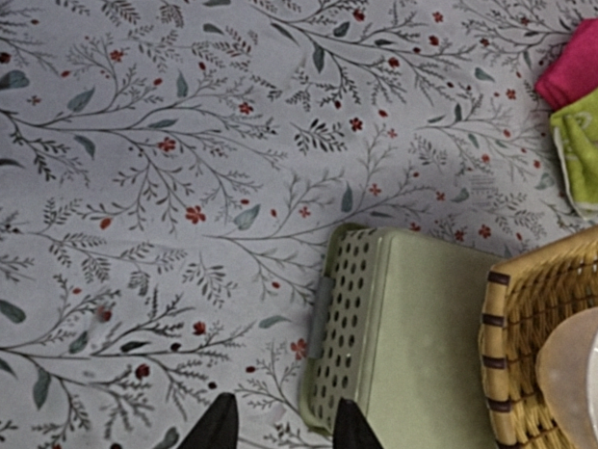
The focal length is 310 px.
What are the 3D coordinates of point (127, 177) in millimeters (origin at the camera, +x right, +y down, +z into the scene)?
(-167, -45, 285)

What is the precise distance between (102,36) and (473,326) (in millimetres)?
438

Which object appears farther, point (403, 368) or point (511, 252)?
point (511, 252)

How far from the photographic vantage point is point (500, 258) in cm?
29.0

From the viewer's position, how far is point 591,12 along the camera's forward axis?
20.58 inches

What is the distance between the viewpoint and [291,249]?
1.050ft

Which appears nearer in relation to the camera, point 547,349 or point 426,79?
point 547,349

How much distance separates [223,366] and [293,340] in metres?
0.068

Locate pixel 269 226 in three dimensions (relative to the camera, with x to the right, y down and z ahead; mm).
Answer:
(-34, 2, 317)

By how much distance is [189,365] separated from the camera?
27.5 centimetres

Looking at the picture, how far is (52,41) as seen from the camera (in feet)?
0.936

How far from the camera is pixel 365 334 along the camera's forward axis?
0.246 m

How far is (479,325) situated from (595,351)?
8.0 cm

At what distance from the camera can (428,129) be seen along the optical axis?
1.294 feet

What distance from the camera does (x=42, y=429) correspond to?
237 mm

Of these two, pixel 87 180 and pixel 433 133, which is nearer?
pixel 87 180

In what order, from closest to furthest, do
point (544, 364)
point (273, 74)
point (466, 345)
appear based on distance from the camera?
1. point (544, 364)
2. point (466, 345)
3. point (273, 74)

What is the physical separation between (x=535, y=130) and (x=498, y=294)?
0.339 meters

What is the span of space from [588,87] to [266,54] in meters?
0.426

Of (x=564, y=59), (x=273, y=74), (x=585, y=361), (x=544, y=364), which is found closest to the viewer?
(x=585, y=361)

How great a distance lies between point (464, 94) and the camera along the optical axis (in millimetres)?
420

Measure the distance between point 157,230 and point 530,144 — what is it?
1.553 ft

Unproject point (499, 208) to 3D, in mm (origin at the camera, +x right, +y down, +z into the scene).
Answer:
(238, -20, 403)
